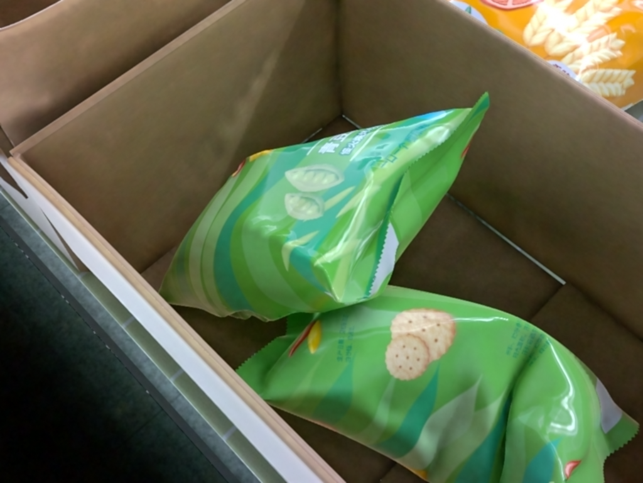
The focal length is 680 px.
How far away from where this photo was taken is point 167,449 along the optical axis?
3.333 feet

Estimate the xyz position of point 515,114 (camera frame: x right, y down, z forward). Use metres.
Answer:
(0.101, -0.066, 0.352)

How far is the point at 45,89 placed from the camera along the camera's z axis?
30.8cm

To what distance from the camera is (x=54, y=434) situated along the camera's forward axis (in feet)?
3.379

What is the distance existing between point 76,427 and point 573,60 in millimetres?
911

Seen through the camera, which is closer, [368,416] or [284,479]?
[368,416]

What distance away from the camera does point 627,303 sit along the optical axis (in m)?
0.387

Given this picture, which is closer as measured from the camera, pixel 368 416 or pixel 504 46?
pixel 368 416

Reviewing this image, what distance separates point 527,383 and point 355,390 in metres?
0.074

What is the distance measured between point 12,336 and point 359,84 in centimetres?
89.3

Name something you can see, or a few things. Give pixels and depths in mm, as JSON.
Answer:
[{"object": "green snack bag", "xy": [309, 201], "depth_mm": 287}]

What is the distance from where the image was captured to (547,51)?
40.8 centimetres

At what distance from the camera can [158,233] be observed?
41.3 cm

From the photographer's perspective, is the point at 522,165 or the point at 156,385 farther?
the point at 156,385

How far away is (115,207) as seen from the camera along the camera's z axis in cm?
36.7

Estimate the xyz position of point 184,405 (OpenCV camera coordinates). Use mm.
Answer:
(-212, 255, 1048)

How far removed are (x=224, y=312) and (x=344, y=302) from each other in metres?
0.101

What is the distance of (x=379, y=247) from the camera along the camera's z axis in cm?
26.2
